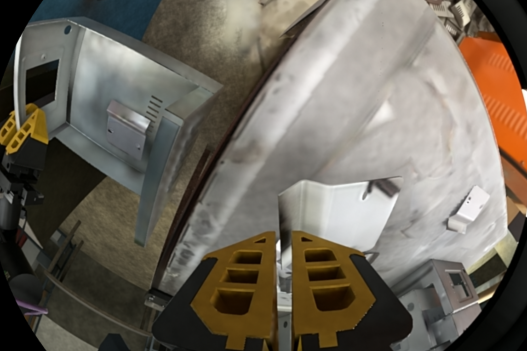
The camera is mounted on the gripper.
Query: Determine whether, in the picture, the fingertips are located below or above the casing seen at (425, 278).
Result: above
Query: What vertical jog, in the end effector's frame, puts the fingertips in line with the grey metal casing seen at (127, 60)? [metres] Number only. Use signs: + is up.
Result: 0.105
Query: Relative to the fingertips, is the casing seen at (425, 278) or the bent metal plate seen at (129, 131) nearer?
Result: bent metal plate
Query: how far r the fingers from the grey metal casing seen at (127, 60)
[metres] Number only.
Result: 0.222
